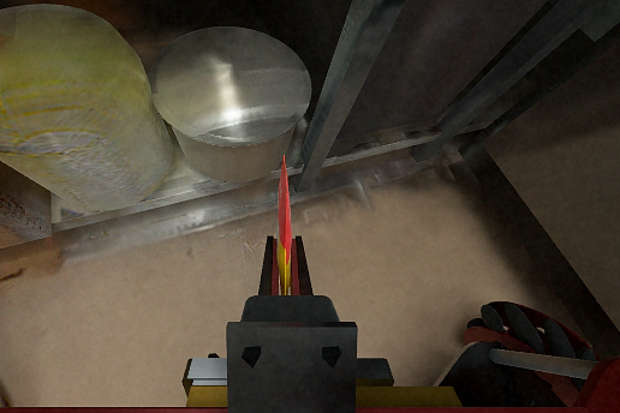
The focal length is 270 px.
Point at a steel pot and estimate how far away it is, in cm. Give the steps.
Location: (234, 90)
Endpoints: (151, 64), (292, 131)
Size in pixels = √((292 − 151)² + (131 − 64)²) = 156 px
Actual size ≈ 24.5 cm
Distance from the camera = focal length × actual size / size in pixels = 270 × 24.5 / 156 = 42.4 cm
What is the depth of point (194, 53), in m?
0.41
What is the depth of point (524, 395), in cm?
40.6
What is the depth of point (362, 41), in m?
0.30
